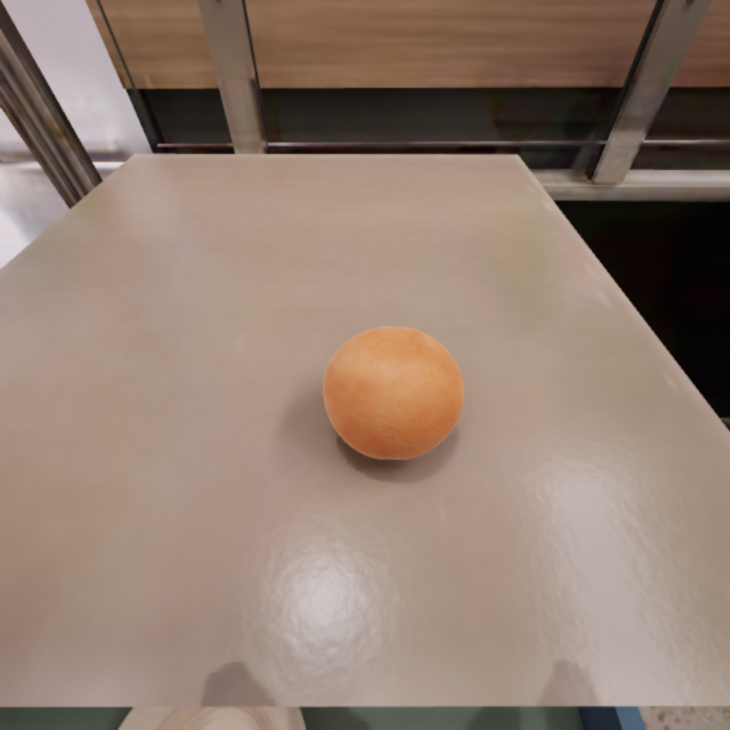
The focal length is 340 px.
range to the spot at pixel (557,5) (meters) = 0.490
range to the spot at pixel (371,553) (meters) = 0.180
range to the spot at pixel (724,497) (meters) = 0.200
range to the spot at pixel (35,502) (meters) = 0.196
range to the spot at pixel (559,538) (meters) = 0.185
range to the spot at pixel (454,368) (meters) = 0.180
